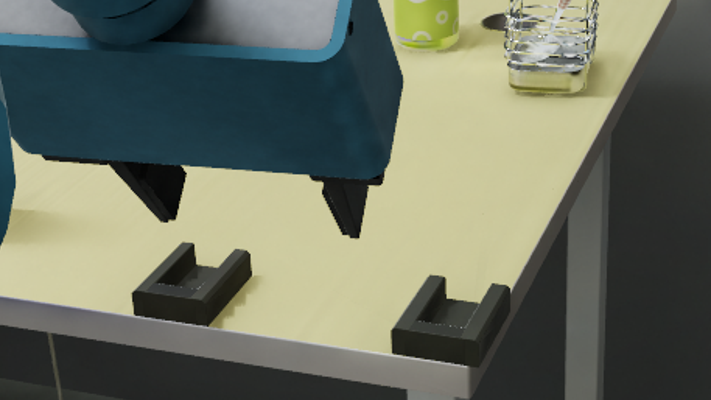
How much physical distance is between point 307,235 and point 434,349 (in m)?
0.205

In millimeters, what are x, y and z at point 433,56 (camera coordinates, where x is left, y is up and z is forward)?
(-77, 141, 1444)

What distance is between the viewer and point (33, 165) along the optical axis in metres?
1.250

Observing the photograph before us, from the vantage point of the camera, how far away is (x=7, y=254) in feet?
3.617

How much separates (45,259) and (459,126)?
38.9 centimetres

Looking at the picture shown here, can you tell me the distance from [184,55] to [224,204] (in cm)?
72.0

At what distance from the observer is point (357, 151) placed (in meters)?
0.490

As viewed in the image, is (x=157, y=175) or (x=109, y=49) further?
(x=157, y=175)

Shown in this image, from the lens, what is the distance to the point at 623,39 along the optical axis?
1.463 m

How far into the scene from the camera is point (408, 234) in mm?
1101

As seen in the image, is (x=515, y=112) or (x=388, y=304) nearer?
(x=388, y=304)

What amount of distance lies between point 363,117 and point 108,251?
656 mm

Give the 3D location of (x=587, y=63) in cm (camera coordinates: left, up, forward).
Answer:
(-20.9, 12.4, 132.3)

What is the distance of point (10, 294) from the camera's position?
1.045 meters

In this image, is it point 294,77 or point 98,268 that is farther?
point 98,268

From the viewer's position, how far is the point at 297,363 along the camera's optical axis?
97.6cm

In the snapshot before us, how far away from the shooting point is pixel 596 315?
1701 mm
